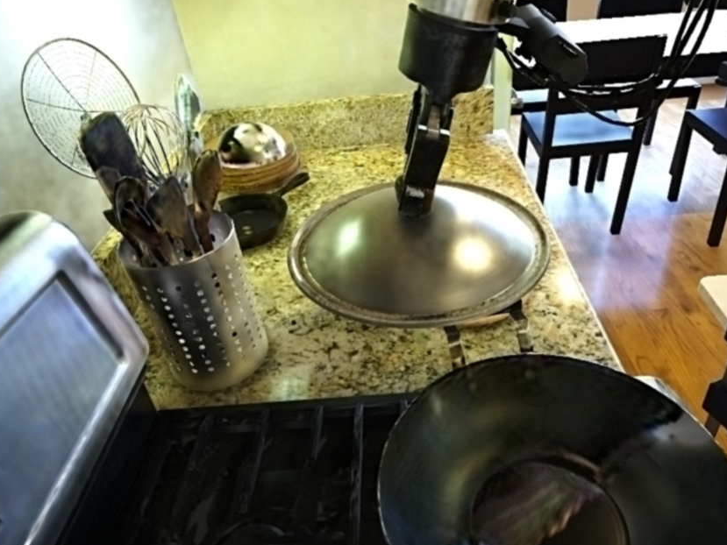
Measured from the camera, the farther of the black serving spoon @ (129, 190) and the whisk @ (141, 111) is the whisk.
Measured from the camera, the farther of the silver utensil holder @ (245, 338) and the small black pan @ (252, 219) is the small black pan.
Measured from the camera, the farther of the spot at pixel (607, 435) and the spot at pixel (84, 32) is the spot at pixel (84, 32).
Measured from the camera, the farther of the silver lid @ (355, 267) and the spot at pixel (626, 53) is the spot at pixel (626, 53).
